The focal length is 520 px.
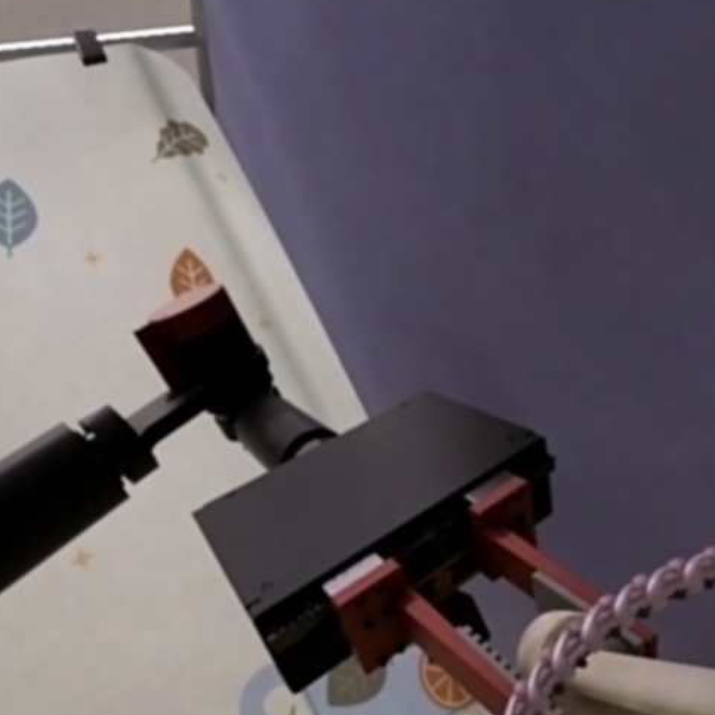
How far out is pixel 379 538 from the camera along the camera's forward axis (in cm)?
18.0

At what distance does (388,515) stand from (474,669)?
6.9cm

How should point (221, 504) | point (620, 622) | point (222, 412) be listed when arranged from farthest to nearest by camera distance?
point (222, 412)
point (221, 504)
point (620, 622)

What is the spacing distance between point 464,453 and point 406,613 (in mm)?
78

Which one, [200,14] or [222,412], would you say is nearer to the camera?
[222,412]

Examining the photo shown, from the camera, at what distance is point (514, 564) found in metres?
0.173

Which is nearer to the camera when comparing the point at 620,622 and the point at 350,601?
the point at 620,622

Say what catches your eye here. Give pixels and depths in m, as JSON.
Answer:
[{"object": "pink beaded headband", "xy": [619, 609], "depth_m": 0.080}]

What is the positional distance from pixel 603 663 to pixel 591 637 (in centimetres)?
4.9

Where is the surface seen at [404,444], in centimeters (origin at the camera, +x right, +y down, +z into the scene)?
(2.4, 4.8, 23.9)

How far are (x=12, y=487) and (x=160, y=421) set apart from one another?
0.083 meters

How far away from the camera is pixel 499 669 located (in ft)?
0.423

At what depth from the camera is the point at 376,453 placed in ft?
0.781

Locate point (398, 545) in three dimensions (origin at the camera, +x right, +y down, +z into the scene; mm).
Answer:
(17, 76, 184)

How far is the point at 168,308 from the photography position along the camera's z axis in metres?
0.353

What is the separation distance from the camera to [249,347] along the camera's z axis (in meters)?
0.358

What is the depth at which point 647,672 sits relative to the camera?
99 millimetres

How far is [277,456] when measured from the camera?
0.280m
